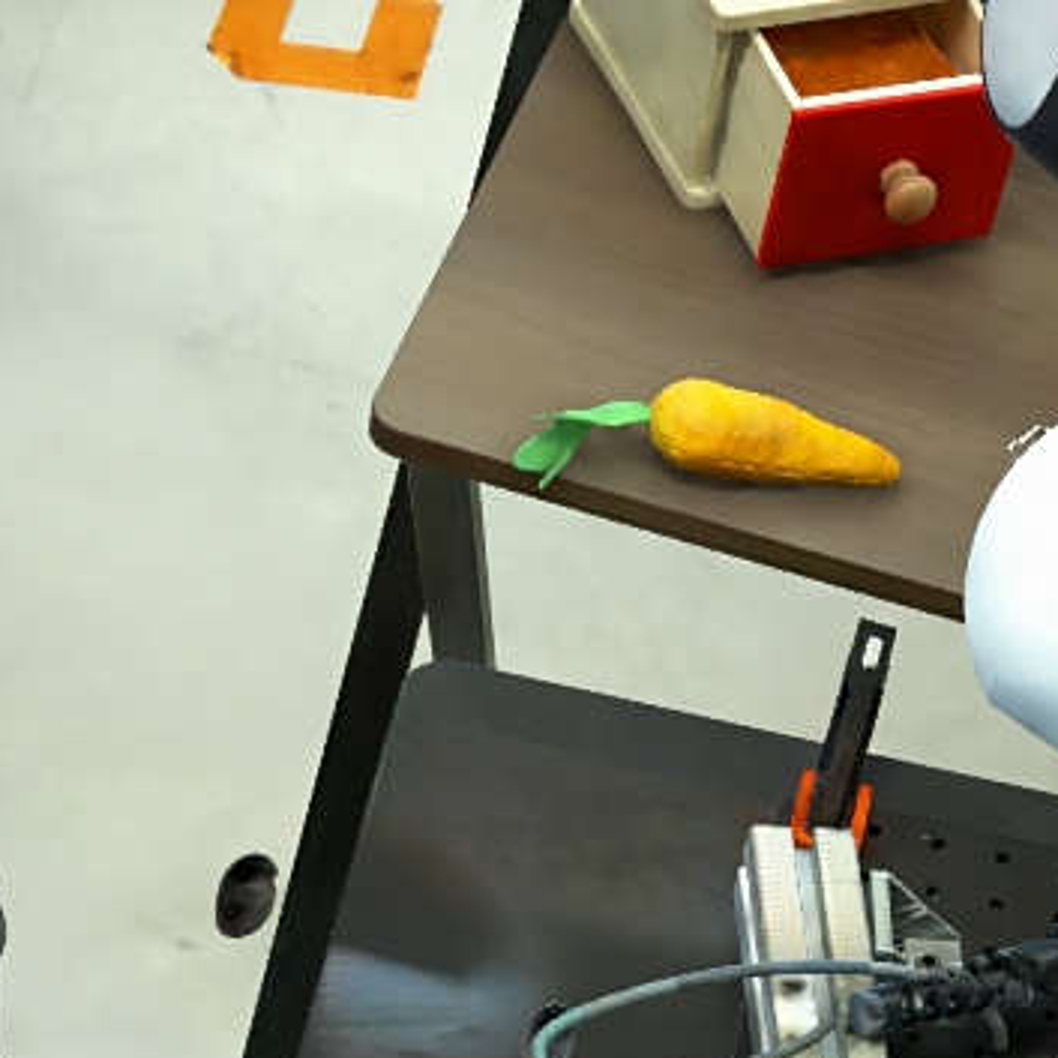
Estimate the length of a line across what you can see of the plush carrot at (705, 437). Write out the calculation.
Actual size ≈ 3.8 cm
Edges: (705, 381), (705, 473)
Apparent size = 473 - 381 = 92 px
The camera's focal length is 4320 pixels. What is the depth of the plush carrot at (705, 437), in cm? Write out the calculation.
Depth = focal length × actual size / apparent size = 4320 × 3.8 / 92 = 178.4 cm
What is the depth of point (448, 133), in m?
3.08
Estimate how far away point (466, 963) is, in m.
1.61
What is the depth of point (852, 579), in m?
1.80
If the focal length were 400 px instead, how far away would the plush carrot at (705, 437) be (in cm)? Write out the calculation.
Depth = focal length × actual size / apparent size = 400 × 3.8 / 92 = 16.5 cm
